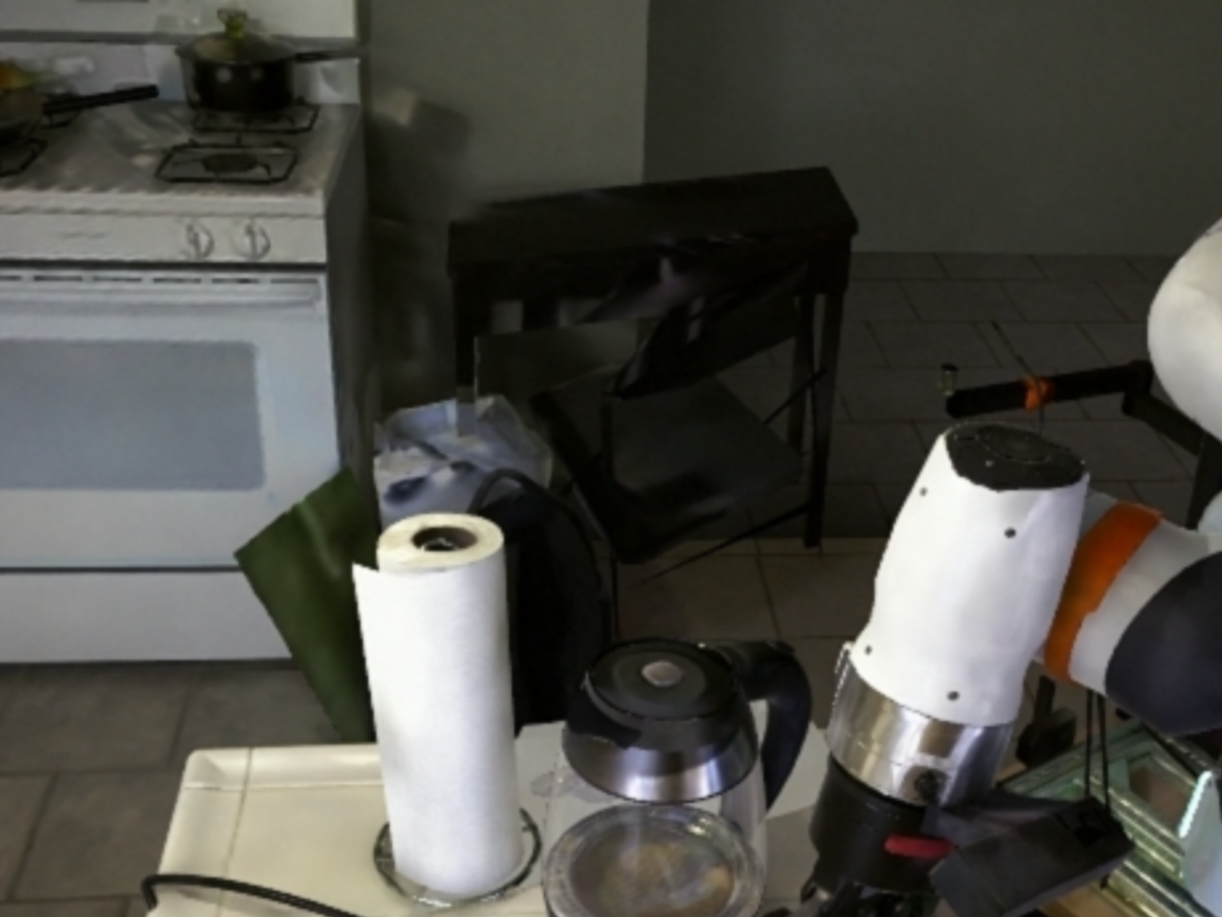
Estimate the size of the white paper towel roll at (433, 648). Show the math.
Real size ≈ 29.5 cm
Endpoints: (425, 514), (450, 892)
Size in pixels = sqrt((450 - 425)^2 + (892 - 514)^2) = 379 px
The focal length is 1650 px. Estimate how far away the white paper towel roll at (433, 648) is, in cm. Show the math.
Distance = focal length * real size / size in pixels = 1650 * 29.5 / 379 = 128.4 cm
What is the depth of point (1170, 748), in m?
1.687
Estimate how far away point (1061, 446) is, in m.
0.798
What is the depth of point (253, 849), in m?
1.279
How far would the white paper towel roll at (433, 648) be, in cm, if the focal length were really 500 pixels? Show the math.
Distance = focal length * real size / size in pixels = 500 * 29.5 / 379 = 38.9 cm
